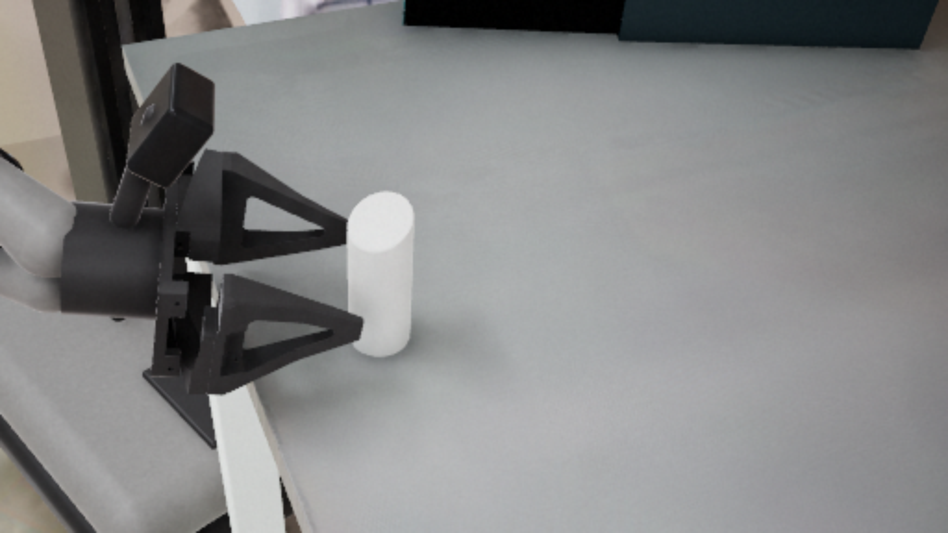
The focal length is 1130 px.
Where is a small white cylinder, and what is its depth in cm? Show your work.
Pixel: (384, 284)
Endpoints: (348, 274), (412, 274)
Size in pixels = 412 - 348 = 64 px
Real size ≈ 3.4 cm
Depth = focal length * real size / size in pixels = 1130 * 3.4 / 64 = 60.0 cm
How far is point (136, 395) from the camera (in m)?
1.310
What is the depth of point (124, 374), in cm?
133.2
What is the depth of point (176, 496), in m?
1.218
